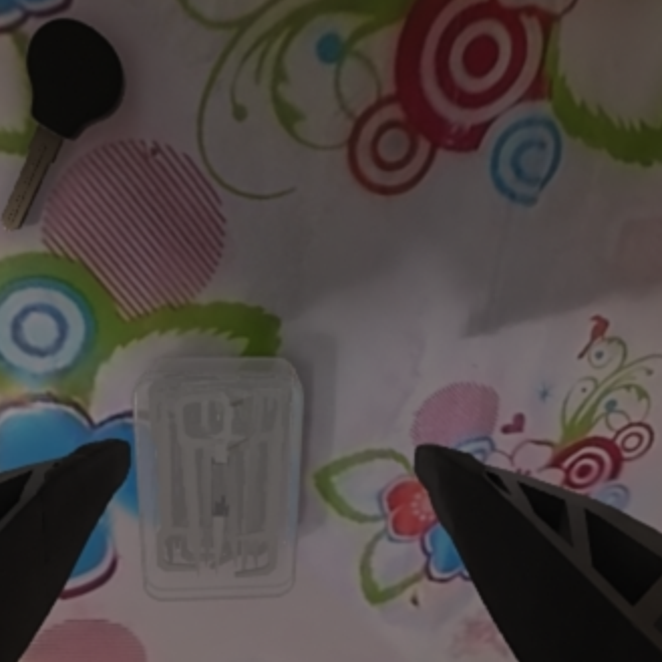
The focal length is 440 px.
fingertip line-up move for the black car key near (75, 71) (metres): 0.06 left, 0.11 up
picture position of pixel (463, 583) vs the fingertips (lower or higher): lower
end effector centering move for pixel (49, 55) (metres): 0.06 left, 0.11 up
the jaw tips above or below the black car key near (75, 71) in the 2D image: below
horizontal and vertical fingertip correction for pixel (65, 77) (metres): 0.06 left, 0.11 up
